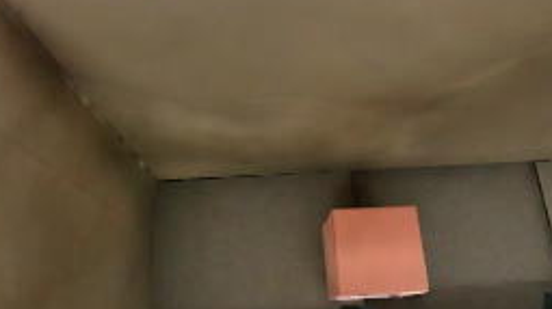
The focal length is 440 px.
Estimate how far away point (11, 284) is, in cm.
9.7
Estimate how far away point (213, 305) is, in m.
0.203
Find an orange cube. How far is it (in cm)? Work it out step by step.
Location: (386, 234)
Opposite edges: (325, 257), (421, 247)
Apparent span = sqrt((421 - 325)^2 + (257 - 247)^2) = 97 px
Actual span: about 4.1 cm
Depth = focal length * actual span / apparent span = 440 * 4.1 / 97 = 18.6 cm
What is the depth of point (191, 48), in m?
0.119
